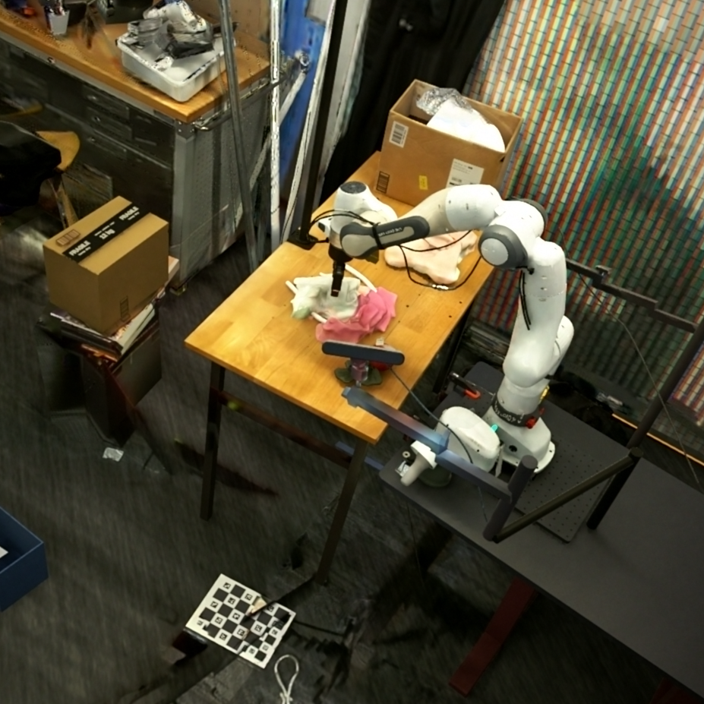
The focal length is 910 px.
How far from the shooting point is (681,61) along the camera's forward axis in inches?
112.04

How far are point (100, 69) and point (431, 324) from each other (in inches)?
60.85

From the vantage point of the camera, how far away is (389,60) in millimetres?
3265

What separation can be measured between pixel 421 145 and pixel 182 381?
133.1 centimetres

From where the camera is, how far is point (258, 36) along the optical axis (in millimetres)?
3654

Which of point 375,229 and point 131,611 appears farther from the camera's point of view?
point 131,611

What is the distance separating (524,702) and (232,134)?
7.376 ft

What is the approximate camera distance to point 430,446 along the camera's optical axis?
191.9 cm

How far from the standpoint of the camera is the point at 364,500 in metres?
3.291

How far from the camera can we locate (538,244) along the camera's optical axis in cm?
212.8

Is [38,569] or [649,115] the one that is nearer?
[38,569]

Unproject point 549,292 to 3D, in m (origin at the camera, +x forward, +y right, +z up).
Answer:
(2.138, 0.465, 0.141)

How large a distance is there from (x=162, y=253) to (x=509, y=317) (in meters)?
1.495

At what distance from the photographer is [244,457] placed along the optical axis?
3.335m

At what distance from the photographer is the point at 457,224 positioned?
217.2cm

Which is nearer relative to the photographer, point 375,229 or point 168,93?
point 375,229

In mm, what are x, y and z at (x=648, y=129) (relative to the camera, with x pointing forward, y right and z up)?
(3025, 989, 742)

